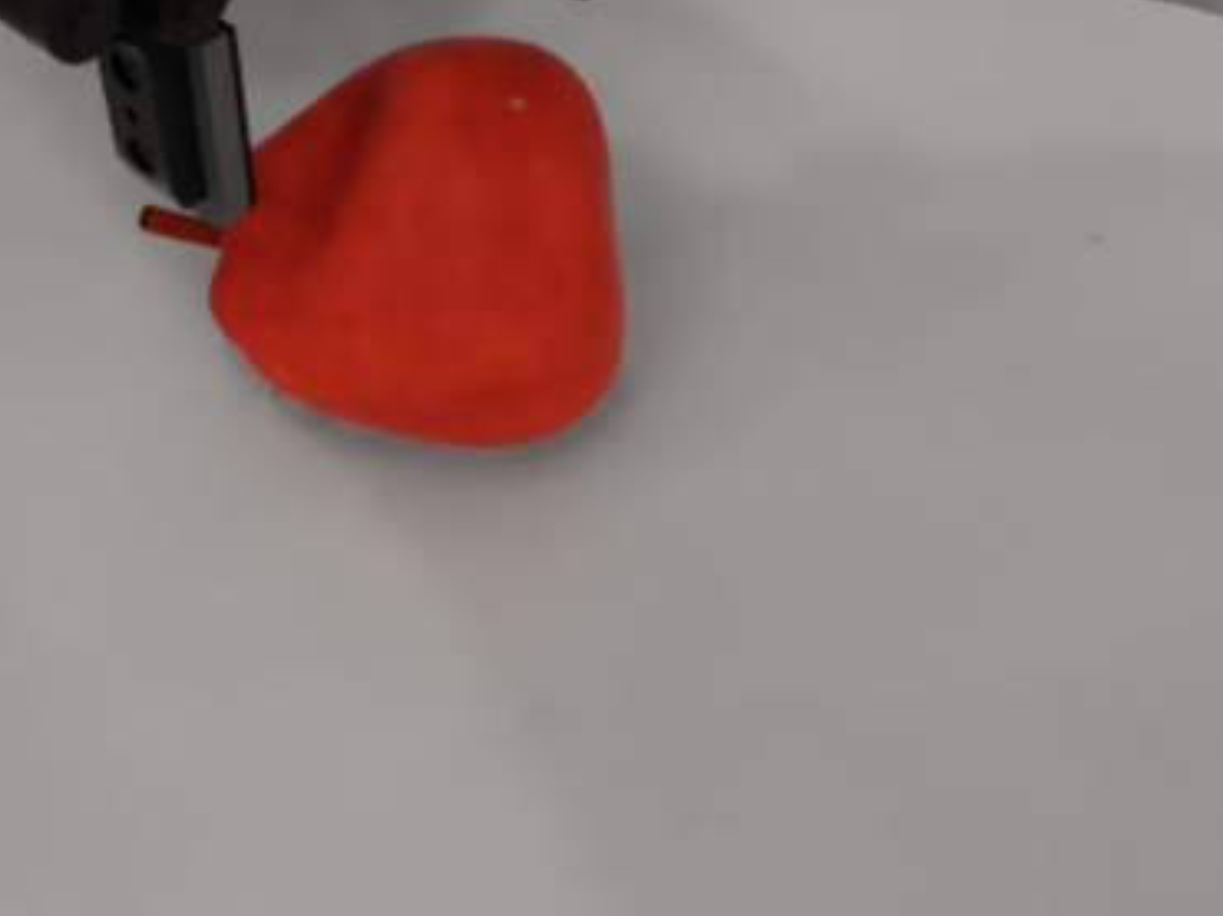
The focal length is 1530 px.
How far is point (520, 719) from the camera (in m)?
0.271
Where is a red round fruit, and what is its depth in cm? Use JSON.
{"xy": [454, 329], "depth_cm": 27.3}
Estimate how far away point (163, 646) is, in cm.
28.3
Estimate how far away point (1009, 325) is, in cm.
33.5
